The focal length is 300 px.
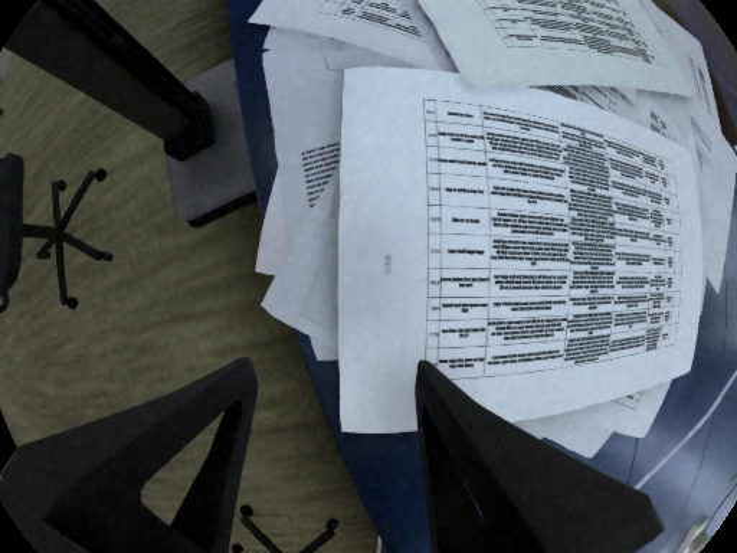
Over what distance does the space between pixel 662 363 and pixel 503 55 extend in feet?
0.888

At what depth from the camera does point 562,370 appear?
154mm

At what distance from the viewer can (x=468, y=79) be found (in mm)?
146

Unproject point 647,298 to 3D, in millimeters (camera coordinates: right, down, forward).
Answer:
(207, 17, 152)

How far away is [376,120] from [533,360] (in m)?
0.165

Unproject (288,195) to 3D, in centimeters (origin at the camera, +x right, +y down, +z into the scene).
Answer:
(-4.4, -4.5, 15.7)

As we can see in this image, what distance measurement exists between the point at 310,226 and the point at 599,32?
1.005 feet

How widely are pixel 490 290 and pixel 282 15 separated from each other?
0.767 ft

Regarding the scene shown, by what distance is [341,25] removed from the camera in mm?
149

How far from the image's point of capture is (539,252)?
0.496 feet

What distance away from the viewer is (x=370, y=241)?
15.1 cm

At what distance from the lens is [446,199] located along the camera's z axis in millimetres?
150

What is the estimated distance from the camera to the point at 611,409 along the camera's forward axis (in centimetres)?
16.3

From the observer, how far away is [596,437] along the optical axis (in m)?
0.164
